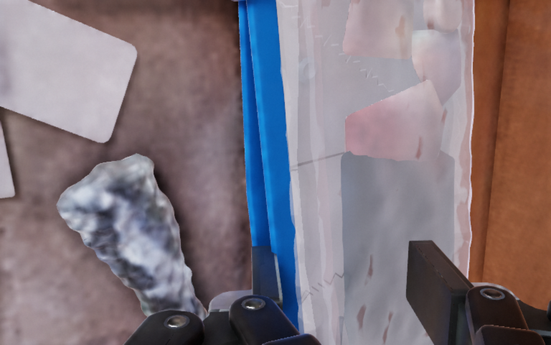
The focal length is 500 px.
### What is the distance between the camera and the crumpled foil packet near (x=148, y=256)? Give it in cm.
16.0

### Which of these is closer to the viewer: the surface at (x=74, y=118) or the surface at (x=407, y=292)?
surface at (x=74, y=118)

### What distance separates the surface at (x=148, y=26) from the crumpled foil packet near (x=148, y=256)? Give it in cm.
7.3

